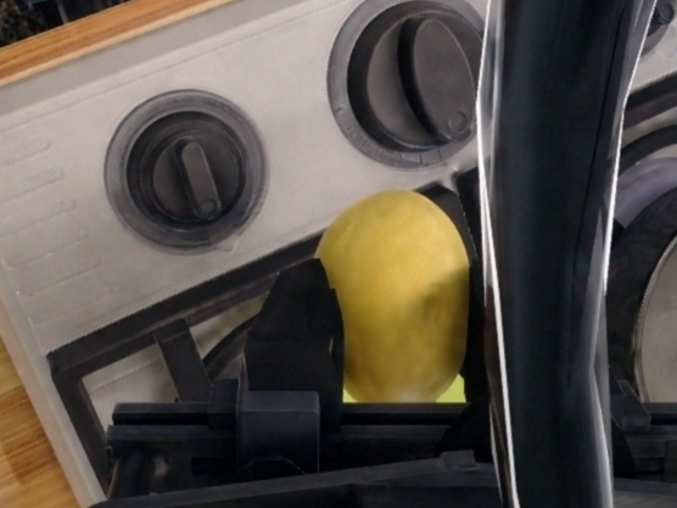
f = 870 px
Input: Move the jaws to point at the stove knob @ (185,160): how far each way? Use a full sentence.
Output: The end effector points straight at the stove knob @ (185,160) after shifting 49 mm to the left and 11 mm up.
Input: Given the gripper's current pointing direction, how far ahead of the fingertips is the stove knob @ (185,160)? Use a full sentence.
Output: In the gripper's forward direction, the gap from the tips to the stove knob @ (185,160) measures 69 mm.
